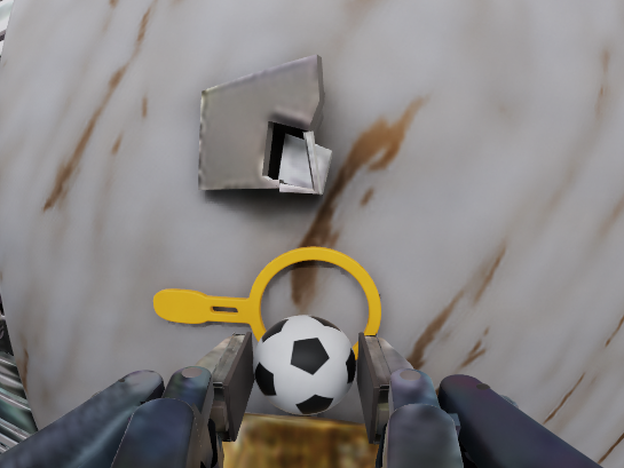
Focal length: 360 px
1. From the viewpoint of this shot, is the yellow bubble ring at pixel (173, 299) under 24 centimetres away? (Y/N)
Y
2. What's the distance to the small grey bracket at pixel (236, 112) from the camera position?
13.8 centimetres
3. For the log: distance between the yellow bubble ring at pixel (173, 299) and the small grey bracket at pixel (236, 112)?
9.3 centimetres
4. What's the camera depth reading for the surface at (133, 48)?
15.3 centimetres
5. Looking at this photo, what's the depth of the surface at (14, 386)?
19.4 centimetres
